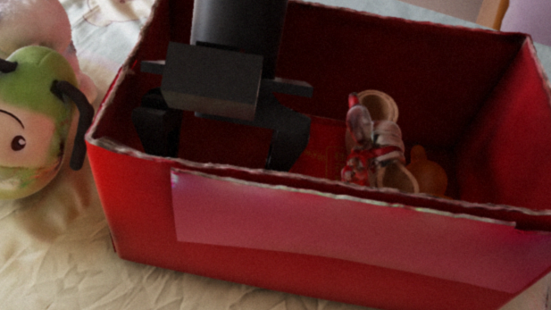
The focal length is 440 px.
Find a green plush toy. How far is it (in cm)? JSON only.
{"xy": [37, 124], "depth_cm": 31.8}
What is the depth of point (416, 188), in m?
0.268
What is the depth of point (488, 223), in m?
0.220
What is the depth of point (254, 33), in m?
0.251
